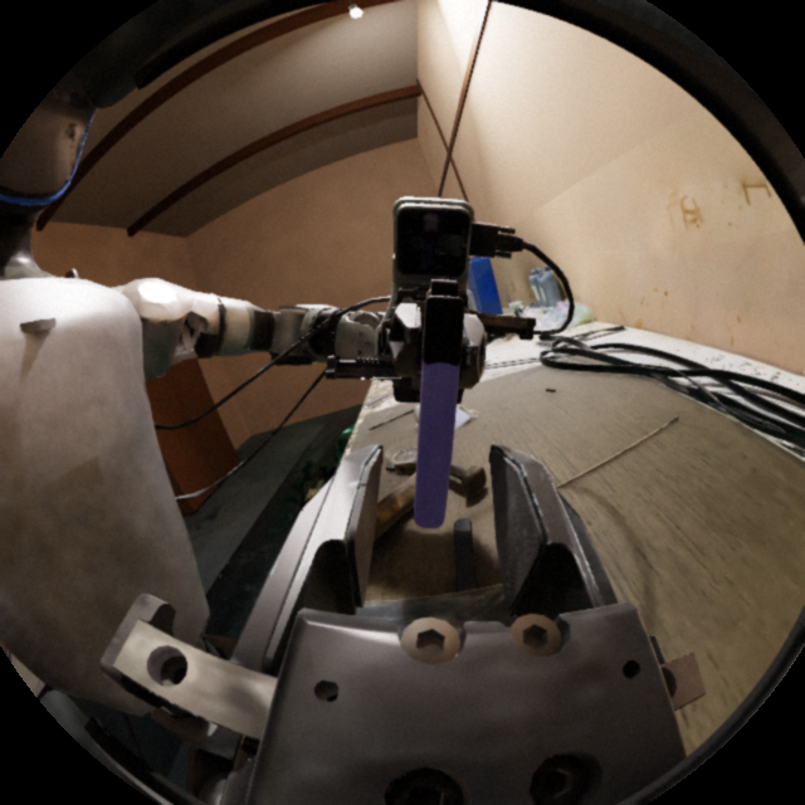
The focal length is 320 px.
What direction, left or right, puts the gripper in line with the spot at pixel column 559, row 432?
Right.
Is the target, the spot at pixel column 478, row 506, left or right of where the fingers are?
Right.
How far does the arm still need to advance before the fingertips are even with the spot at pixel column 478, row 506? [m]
0.138 metres.
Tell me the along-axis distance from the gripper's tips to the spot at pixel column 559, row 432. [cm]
24.1 centimetres.
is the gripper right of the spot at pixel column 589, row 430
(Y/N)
N.
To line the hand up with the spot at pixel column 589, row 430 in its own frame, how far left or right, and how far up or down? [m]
0.202 metres right; 0.121 metres down.
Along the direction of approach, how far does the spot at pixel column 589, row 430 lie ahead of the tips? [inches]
8.8 inches.
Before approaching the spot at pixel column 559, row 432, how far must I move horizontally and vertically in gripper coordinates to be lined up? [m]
0.170 metres right; 0.133 metres down.
